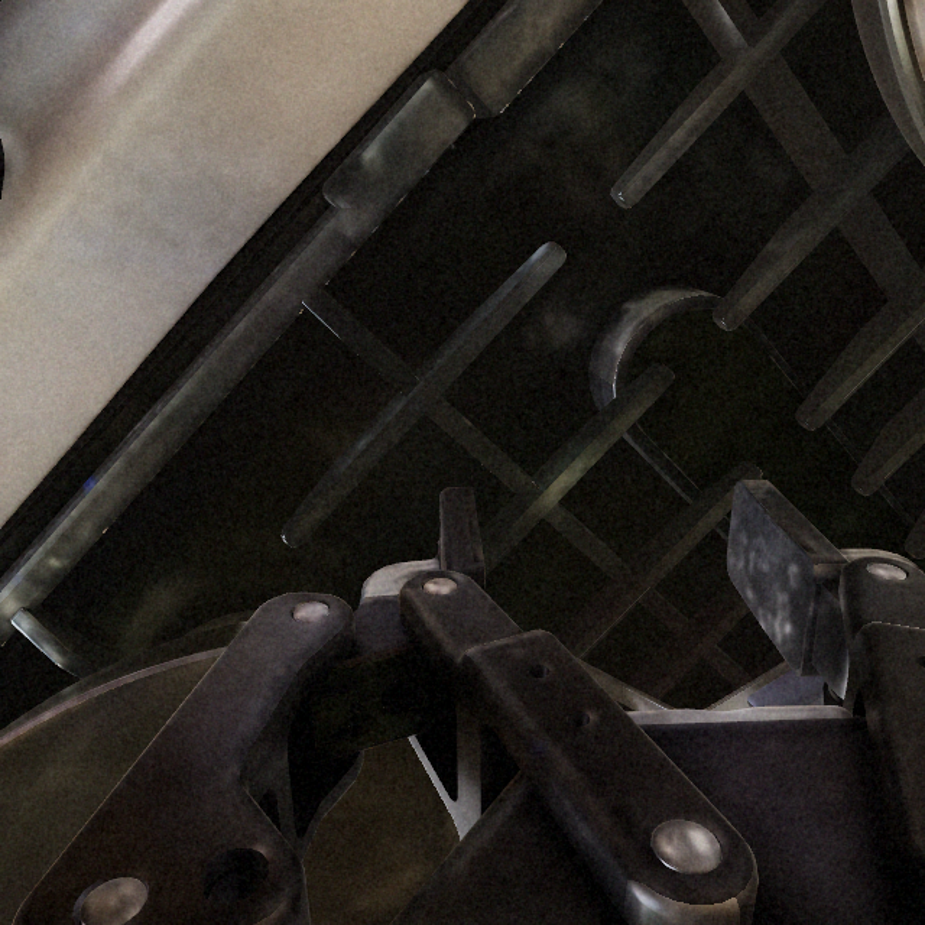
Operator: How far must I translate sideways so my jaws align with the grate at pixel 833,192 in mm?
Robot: 103 millimeters right
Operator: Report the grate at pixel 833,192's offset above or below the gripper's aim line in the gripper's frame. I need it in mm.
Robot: 57 millimeters up
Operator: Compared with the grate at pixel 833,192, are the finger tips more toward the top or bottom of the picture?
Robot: Bottom
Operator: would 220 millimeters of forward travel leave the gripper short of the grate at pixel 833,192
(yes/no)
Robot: No
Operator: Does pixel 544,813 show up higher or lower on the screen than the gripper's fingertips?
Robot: Lower
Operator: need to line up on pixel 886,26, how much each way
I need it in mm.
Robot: 84 millimeters right / 101 millimeters up
